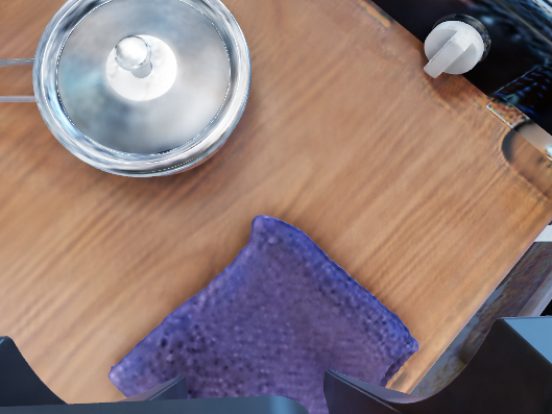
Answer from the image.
Input: From this vantage point, how far off is the spot at pixel (445,188)?
Output: around 18.6 cm
Input: At what distance from the camera does the stove knob at (453,47) appear?
Output: around 16.5 cm
Input: What distance is the silver pot lid at (156,50) from the camera at?
Output: around 15.0 cm
Input: The spot at pixel (63,119) vs the spot at pixel (129,274): is the first one nearer the camera?
Output: yes
